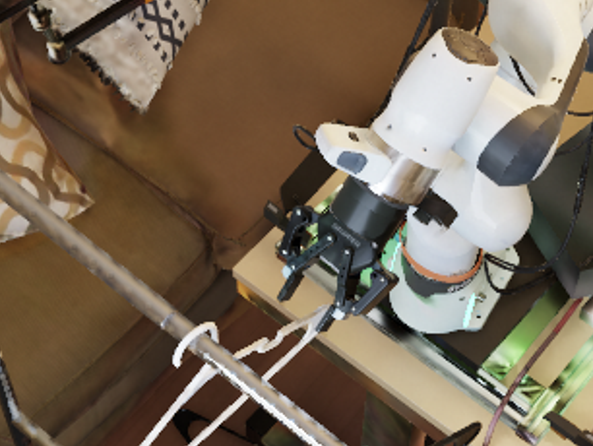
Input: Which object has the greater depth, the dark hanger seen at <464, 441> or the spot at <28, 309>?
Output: spot at <28, 309>
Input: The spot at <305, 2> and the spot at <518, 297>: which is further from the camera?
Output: spot at <305, 2>
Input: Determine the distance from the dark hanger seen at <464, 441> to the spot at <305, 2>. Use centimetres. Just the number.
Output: 172
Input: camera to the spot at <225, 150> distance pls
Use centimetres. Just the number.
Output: 321
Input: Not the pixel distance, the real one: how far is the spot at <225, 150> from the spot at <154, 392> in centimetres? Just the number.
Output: 55
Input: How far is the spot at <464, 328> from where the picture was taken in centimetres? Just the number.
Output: 262
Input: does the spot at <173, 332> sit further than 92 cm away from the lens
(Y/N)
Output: Y
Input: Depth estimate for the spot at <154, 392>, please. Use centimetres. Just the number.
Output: 341
